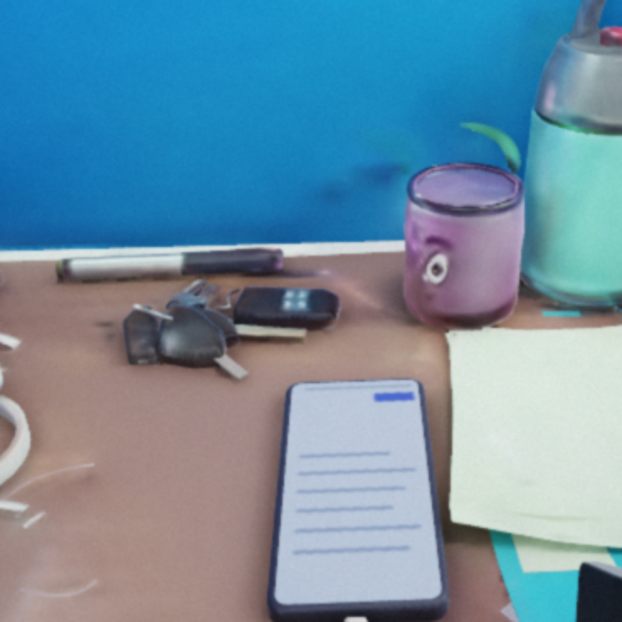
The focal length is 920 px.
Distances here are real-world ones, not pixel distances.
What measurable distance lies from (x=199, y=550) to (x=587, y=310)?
29.8 centimetres

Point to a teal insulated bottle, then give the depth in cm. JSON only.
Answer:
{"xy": [577, 184], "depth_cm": 53.7}

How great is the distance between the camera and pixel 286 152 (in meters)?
0.637

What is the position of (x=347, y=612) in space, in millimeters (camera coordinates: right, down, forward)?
(15, 123, 369)

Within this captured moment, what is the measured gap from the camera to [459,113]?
2.029ft

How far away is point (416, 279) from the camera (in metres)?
0.556

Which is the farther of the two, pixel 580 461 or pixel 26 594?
pixel 580 461

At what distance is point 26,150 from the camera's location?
642 millimetres

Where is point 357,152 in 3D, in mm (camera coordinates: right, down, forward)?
(32, -109, 635)

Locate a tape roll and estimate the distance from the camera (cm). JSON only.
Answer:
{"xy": [14, 459], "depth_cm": 46.5}

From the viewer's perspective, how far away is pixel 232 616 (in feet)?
1.251

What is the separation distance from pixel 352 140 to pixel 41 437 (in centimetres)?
28.7

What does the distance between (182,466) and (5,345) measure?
0.172 metres

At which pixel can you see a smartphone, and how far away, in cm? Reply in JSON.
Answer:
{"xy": [358, 552], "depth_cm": 39.4}

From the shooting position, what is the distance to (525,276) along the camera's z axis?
23.46 inches

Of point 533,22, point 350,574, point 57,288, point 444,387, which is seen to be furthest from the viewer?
point 57,288

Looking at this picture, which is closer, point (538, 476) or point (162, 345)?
point (538, 476)

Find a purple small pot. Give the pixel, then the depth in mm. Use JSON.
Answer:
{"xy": [456, 269], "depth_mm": 534}

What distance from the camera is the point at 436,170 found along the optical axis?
0.567 meters

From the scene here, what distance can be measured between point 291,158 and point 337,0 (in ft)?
0.360

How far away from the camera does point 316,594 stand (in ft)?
1.231

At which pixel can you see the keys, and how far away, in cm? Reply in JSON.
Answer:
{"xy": [210, 333], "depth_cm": 54.4}
